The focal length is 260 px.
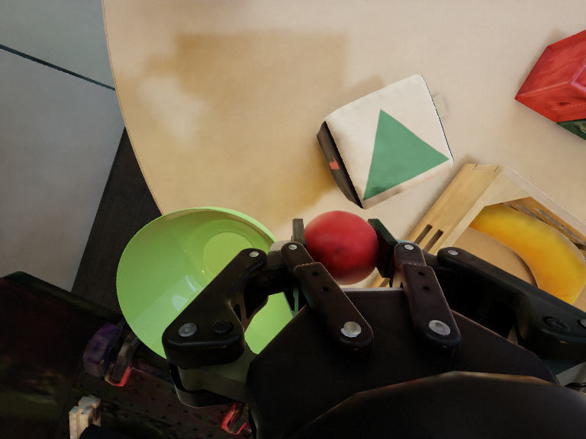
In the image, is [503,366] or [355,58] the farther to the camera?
[355,58]

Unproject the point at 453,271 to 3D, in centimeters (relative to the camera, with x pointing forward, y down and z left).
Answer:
(11.9, 2.4, -7.4)

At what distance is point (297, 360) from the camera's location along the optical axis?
0.233 feet

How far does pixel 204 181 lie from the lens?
0.916 ft

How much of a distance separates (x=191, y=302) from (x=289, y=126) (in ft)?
0.72

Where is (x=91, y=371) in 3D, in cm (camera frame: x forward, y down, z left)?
(33.9, 20.1, 26.6)

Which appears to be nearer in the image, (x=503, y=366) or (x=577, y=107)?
(x=503, y=366)

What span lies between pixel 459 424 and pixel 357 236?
0.10m

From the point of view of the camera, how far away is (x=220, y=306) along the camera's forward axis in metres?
0.09

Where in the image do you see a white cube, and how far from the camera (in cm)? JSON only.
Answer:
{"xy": [375, 152], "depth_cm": 19.1}

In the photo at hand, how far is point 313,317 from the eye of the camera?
86 millimetres

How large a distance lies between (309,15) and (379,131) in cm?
14.6

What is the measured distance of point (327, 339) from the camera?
7.7 cm

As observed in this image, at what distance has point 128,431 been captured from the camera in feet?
1.30

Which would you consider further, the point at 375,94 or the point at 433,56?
the point at 433,56

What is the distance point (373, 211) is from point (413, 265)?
19.1 cm

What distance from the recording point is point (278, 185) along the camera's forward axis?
281mm

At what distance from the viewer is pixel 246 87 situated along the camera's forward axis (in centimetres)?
25.7
